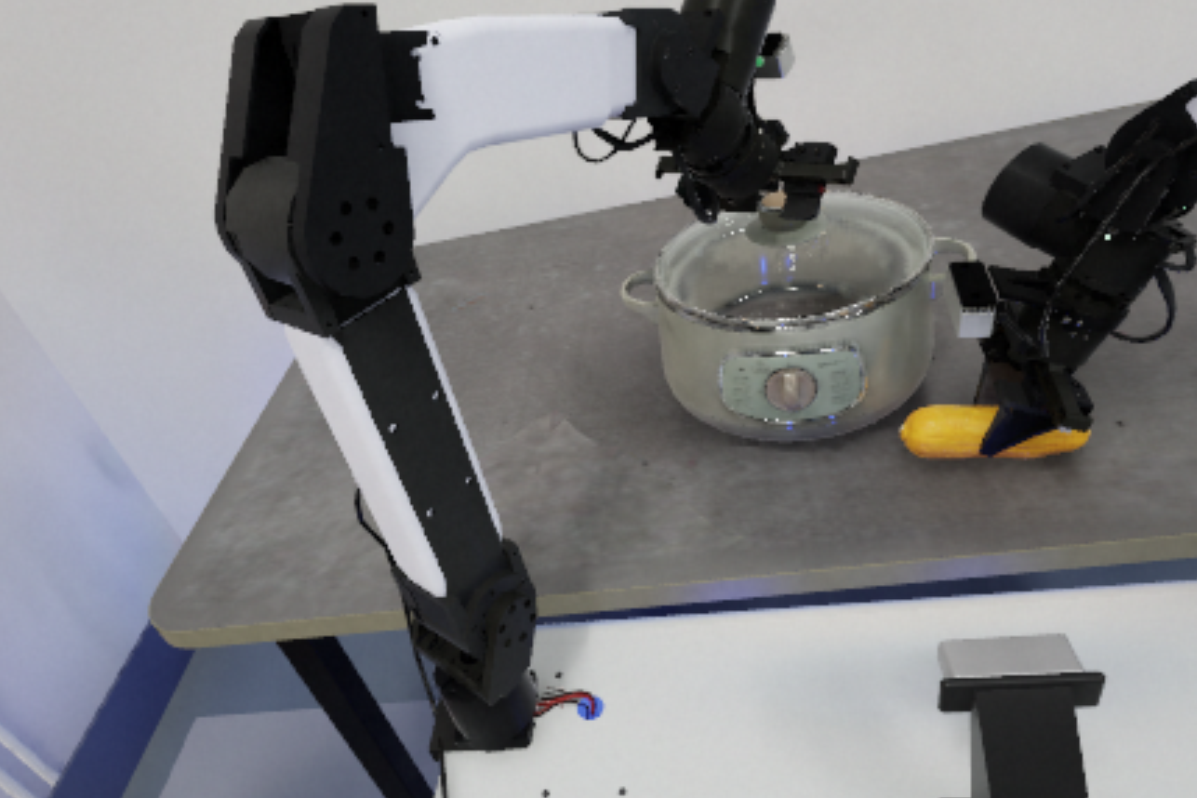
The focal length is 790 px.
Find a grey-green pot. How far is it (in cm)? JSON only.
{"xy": [885, 344], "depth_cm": 64.4}
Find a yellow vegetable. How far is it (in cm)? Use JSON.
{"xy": [938, 431], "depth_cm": 63.6}
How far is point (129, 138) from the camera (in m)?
1.244
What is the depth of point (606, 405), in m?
0.835
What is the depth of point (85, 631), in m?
1.519
